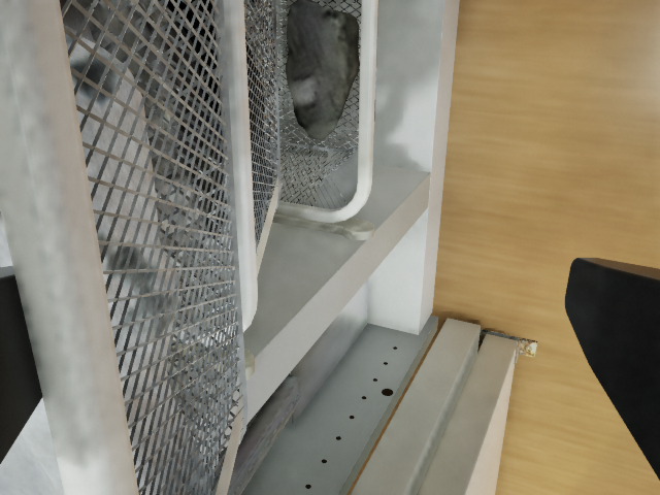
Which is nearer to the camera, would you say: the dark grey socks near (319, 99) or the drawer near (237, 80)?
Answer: The drawer
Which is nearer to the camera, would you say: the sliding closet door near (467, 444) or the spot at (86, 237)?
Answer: The spot at (86, 237)
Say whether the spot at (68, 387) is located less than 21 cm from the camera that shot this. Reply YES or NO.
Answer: YES
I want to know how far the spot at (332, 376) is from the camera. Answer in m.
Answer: Roughly 0.684 m
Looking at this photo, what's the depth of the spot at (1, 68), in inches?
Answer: Roughly 3.1 in
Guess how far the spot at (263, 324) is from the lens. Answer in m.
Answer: Roughly 0.405 m
